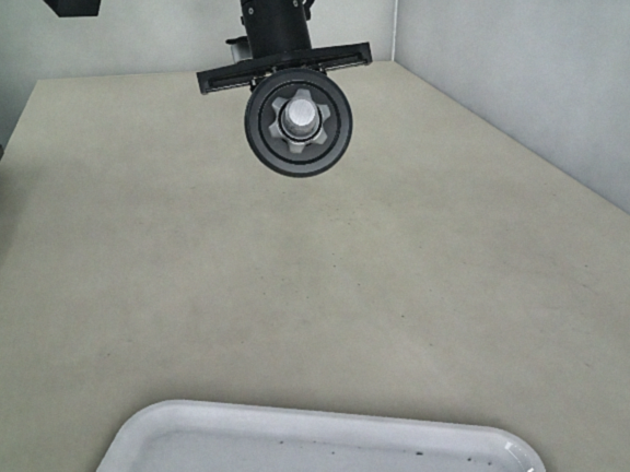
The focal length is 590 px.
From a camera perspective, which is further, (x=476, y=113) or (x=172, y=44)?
(x=172, y=44)

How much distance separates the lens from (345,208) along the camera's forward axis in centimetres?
66.8

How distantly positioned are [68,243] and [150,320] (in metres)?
0.170

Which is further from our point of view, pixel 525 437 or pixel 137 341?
pixel 137 341

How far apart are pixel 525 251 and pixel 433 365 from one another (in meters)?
0.202

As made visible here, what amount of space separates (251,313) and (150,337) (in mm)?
82

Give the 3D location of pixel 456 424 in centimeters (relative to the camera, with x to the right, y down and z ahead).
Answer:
(9.2, 12.2, 37.6)

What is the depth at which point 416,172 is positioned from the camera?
75.3 centimetres

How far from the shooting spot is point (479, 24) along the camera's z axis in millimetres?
906

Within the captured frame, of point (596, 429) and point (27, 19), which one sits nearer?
point (596, 429)

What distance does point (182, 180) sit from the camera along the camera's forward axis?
0.736 metres

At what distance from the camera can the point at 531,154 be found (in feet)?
2.628

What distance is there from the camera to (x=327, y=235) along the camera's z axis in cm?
61.5

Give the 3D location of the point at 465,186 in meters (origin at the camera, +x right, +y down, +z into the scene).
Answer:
(0.185, -0.061, 0.715)

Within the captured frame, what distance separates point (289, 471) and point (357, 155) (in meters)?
0.515

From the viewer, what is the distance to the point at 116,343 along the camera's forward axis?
473mm

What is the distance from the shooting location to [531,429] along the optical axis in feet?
1.268
